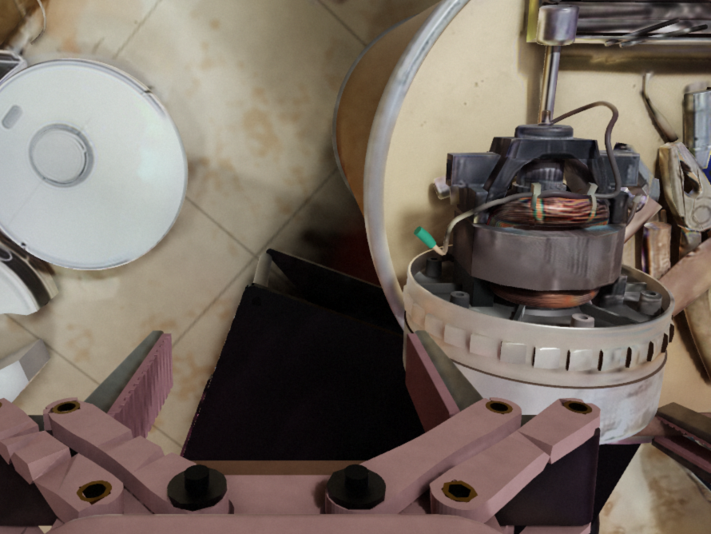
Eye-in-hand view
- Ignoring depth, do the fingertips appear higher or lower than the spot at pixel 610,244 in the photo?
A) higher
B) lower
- B
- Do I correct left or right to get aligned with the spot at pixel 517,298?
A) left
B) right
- B
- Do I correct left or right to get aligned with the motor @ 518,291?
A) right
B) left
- A
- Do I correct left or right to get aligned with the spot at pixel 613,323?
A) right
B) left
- A
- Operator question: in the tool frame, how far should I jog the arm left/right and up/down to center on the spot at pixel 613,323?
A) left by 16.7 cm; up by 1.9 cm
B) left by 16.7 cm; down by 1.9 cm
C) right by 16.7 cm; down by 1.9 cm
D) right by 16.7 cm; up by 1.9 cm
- C
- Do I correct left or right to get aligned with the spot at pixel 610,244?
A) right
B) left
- A
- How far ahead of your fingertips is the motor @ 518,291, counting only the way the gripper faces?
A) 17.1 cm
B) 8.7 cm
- B
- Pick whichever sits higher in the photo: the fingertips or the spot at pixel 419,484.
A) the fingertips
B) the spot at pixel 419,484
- A
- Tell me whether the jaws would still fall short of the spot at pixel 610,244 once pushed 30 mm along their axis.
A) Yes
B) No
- A
